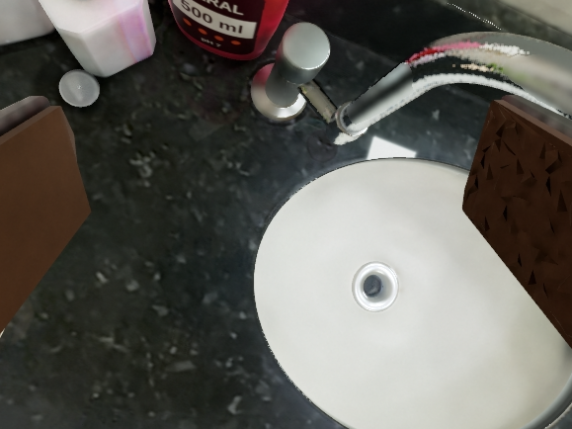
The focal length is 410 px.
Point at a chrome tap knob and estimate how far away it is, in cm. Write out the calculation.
Pixel: (308, 56)
Edge pixels: (280, 42), (324, 64)
Apparent size = √((324 - 280)² + (64 - 42)²) = 49 px
Actual size ≈ 3.0 cm
Distance = focal length · actual size / apparent size = 410 · 3.0 / 49 = 25.1 cm
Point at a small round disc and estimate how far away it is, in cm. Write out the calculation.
Pixel: (84, 82)
Edge pixels: (79, 69), (79, 106)
Apparent size = 106 - 69 = 37 px
Actual size ≈ 2.8 cm
Distance = focal length · actual size / apparent size = 410 · 2.8 / 37 = 31.0 cm
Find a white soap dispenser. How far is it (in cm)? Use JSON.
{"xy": [125, 40], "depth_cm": 27.3}
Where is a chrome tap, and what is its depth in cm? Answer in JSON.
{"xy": [269, 98], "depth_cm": 32.2}
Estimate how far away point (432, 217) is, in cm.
46.7
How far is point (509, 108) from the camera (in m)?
0.076
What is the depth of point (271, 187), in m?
0.328
